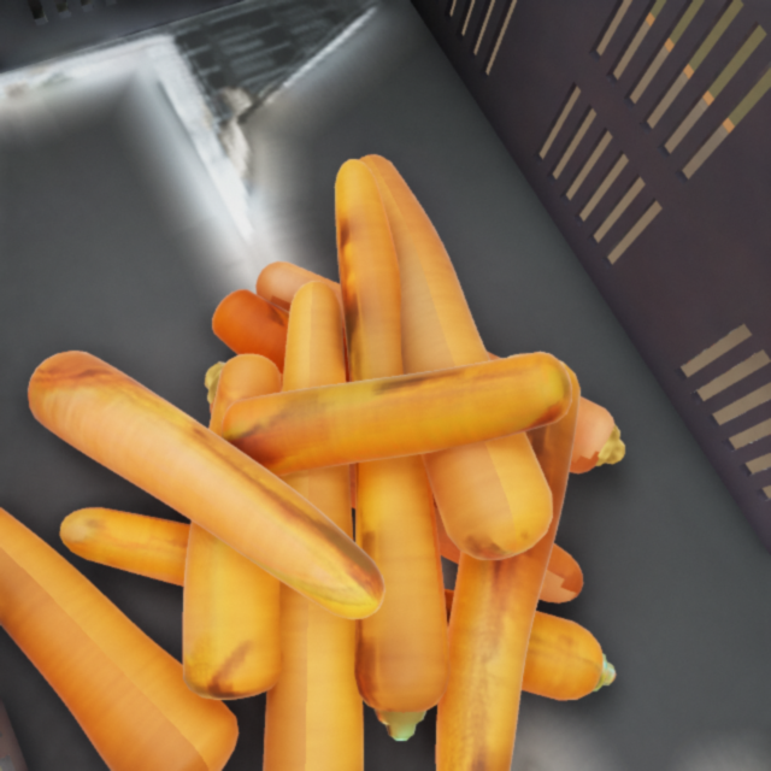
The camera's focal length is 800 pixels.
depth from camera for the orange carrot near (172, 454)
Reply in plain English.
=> From the look of it, the orange carrot near (172, 454) is 28.9 centimetres from the camera.
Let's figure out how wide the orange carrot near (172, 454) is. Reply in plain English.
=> In reality, the orange carrot near (172, 454) is 3.0 centimetres wide.
